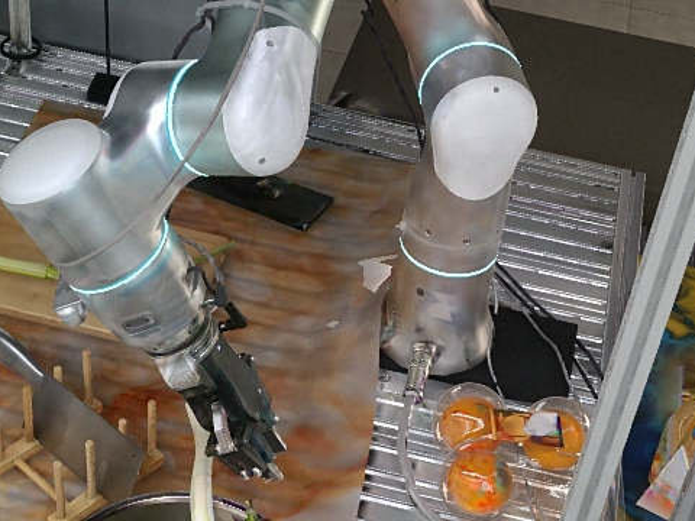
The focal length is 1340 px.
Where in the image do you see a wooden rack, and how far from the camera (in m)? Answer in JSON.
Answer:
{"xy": [0, 458], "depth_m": 1.550}

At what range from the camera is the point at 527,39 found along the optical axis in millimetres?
2536

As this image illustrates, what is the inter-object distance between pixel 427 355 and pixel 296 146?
0.616m

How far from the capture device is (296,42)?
1128mm

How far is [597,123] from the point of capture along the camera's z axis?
92.31 inches

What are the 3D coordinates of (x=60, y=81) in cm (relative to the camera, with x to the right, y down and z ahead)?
(-46.2, -28.8, 217.1)

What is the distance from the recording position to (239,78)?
3.568ft

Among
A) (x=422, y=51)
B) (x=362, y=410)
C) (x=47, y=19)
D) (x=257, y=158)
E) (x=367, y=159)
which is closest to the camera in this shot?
(x=257, y=158)

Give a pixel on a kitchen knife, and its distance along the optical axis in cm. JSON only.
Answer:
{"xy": [68, 433], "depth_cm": 155.1}

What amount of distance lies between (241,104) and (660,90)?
1532 mm

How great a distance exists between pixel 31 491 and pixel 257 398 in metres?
0.387

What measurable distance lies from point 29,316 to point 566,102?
1088 mm

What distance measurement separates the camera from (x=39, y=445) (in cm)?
158.4

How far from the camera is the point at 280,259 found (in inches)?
74.54

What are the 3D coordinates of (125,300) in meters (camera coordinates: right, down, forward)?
(-0.189, 0.034, 1.145)

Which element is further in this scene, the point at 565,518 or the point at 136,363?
the point at 136,363

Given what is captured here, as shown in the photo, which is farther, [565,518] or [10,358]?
[10,358]

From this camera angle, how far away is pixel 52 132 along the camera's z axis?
3.634ft

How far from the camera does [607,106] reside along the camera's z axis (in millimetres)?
2390
